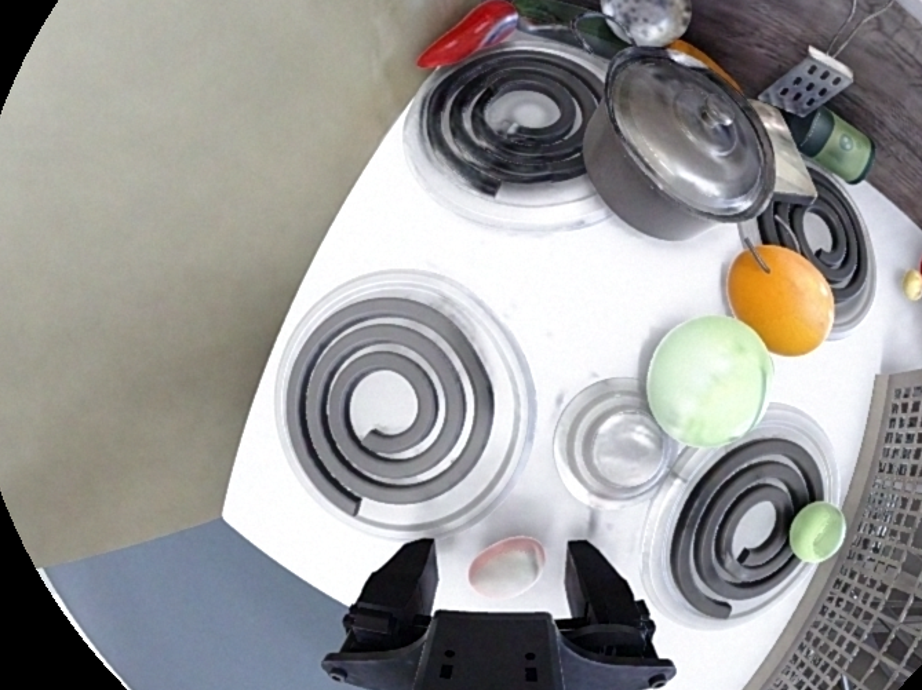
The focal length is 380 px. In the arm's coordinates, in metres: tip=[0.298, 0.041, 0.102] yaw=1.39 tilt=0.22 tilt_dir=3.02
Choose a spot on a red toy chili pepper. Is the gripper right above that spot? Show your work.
Red toy chili pepper: at (489, 29)
Where the gripper would land: (502, 550)
Offset right in the picture ≈ -0.010 m
Offset up in the picture ≈ 0.267 m
Picture right, in the arm's axes = (cos(yaw), sin(yaw)) = (cos(1.39), sin(1.39)) = (0.180, 0.984)
Picture up, in the arm's axes = (-sin(yaw), cos(yaw)) = (-0.984, 0.180)
Move = offset right × picture right + offset up × picture up = -0.010 × (0.180, 0.984) + 0.267 × (-0.984, 0.180) = (-0.265, 0.038) m
Target = tip + move = (0.298, 0.041) + (-0.265, 0.038) = (0.033, 0.079) m
Length of the move = √((-0.265)² + 0.038²) = 0.268 m
Lined up (within 0.02 m)? 0.268 ≥ 0.02, so no
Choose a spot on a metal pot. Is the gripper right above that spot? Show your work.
Metal pot: at (623, 197)
Where the gripper would land: (502, 550)
Offset right in the picture ≈ 0.051 m
Offset up in the picture ≈ 0.154 m
Picture right, in the arm's axes = (cos(yaw), sin(yaw)) = (cos(1.39), sin(1.39)) = (0.180, 0.984)
Picture up, in the arm's axes = (-sin(yaw), cos(yaw)) = (-0.984, 0.180)
Move = offset right × picture right + offset up × picture up = 0.051 × (0.180, 0.984) + 0.154 × (-0.984, 0.180) = (-0.142, 0.078) m
Target = tip + move = (0.298, 0.041) + (-0.142, 0.078) = (0.156, 0.119) m
Length of the move = √((-0.142)² + 0.078²) = 0.162 m
Lined up (within 0.02 m)? 0.162 ≥ 0.02, so no
